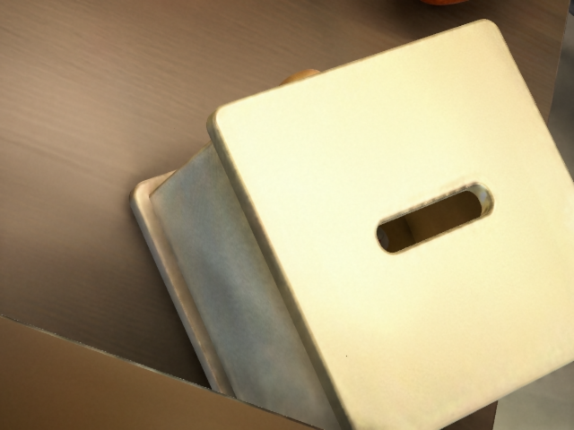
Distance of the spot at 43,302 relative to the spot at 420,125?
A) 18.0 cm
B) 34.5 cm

A

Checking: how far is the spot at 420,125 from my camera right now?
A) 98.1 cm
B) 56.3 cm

B

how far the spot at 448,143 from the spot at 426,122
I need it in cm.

1.3 cm.

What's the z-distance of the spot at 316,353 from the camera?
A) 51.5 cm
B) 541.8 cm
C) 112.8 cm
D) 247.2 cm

A

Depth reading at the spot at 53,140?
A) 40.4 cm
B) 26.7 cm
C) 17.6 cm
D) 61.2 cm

D

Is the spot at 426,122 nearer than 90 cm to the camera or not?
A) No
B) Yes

B

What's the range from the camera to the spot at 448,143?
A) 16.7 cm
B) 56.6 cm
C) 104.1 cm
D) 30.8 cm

B

